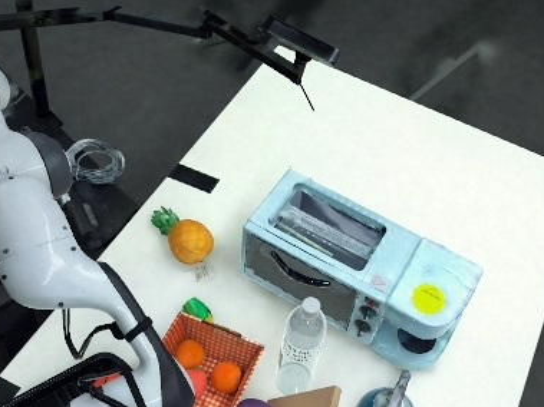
Query: What depth would a depth sensor at the camera report for the clear water bottle at pixel (294, 344)? Roughly is fine.
Result: approx. 133 cm
Query: what depth is the light blue toaster oven at pixel (409, 318) at
Roughly is fine.
Result: approx. 140 cm
Query: Depth to the orange toy pineapple at pixel (191, 234), please. Roughly is fine.
Result: approx. 161 cm
Query: Give the depth of the point at (339, 270) relative to the camera. Roughly is fine.
Result: approx. 144 cm
Query: Quick one: depth of the point at (514, 301)? Roughly is fine.
Result: approx. 167 cm
Query: Find out if the point at (342, 151) is farther than 300 cm from the camera
Result: no
Query: The clear water bottle at pixel (294, 344) from the point at (147, 148), distance? Roughly is fine.
Result: approx. 167 cm
Query: Compare the depth of the point at (147, 148) and the point at (0, 178). Which is farther?
Result: the point at (147, 148)
